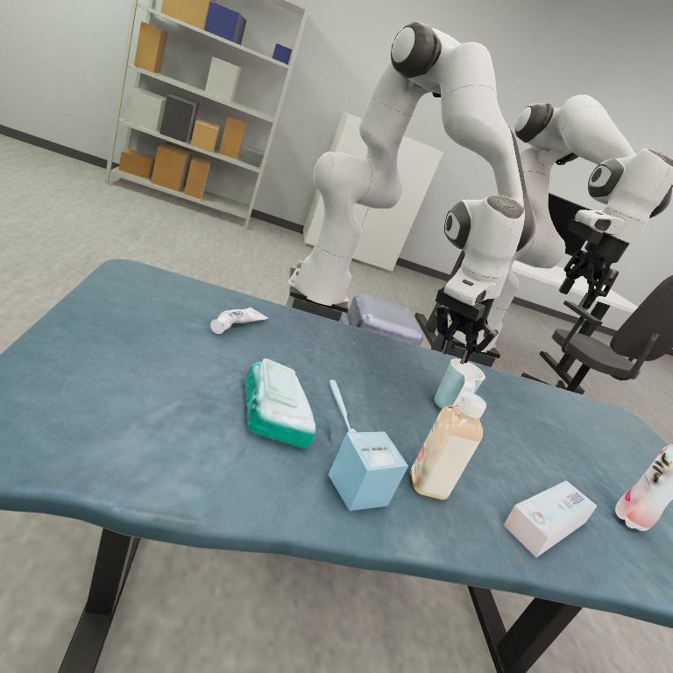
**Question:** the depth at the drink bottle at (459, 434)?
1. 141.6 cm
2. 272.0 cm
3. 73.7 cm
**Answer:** 3

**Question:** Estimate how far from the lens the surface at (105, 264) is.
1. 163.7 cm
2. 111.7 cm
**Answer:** 2

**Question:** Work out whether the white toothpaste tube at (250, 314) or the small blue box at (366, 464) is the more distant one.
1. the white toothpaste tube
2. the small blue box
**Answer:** 1

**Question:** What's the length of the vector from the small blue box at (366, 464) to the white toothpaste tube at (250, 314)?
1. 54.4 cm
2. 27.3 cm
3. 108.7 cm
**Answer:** 1

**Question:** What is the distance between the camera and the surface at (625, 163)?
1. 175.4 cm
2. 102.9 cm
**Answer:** 2

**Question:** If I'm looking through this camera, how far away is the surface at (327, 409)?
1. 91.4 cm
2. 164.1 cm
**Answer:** 1

